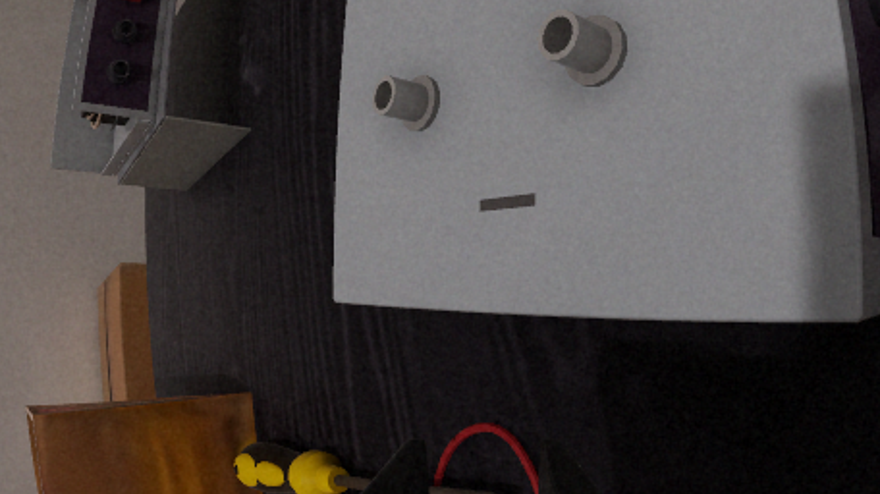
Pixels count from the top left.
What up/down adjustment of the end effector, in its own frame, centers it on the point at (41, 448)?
down by 125 millimetres
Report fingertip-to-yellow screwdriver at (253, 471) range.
~255 millimetres
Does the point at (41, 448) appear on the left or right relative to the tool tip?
left
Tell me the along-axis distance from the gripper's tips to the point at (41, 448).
~116 millimetres
